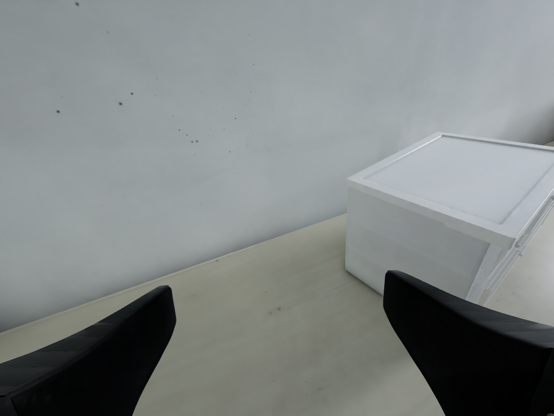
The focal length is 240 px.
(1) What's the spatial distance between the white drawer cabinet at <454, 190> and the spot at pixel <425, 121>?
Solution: approx 43 centimeters
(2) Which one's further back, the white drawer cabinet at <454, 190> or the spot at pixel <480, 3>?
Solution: My answer is the spot at pixel <480, 3>.
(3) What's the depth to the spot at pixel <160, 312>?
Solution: 10 centimeters or so.
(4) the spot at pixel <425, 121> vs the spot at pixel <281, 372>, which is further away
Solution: The spot at pixel <425, 121> is further away.
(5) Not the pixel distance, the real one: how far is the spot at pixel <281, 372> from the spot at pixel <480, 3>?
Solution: That's roughly 95 centimeters.
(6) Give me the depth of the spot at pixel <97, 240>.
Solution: Close to 54 centimeters.
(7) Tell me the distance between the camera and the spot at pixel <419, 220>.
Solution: Estimated at 36 centimeters.
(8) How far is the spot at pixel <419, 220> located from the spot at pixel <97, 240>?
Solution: I'd say 63 centimeters.
